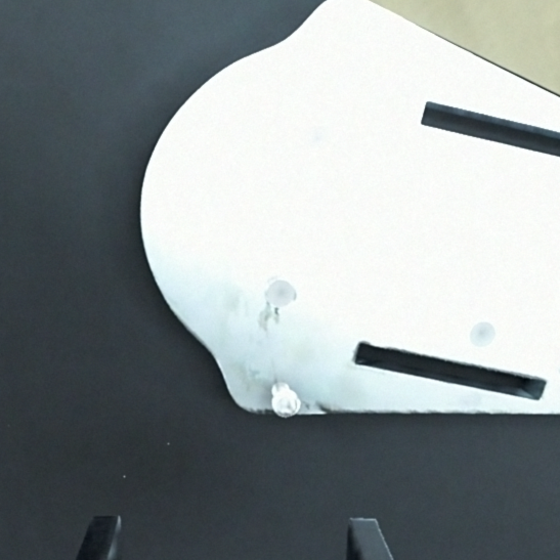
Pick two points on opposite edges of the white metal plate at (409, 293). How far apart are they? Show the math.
Real size ≈ 16.7 cm
Endpoints: (353, 413), (514, 76)
Size in pixels = √((514 - 353)² + (413 - 76)²) = 373 px
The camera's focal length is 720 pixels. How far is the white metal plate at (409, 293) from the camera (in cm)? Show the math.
Distance = focal length × real size / size in pixels = 720 × 16.7 / 373 = 32.2 cm
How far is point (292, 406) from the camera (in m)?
0.32
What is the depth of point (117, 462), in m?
0.38
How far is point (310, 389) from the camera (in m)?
0.35
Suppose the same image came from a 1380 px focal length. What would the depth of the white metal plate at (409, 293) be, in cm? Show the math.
Distance = focal length × real size / size in pixels = 1380 × 16.7 / 373 = 61.8 cm
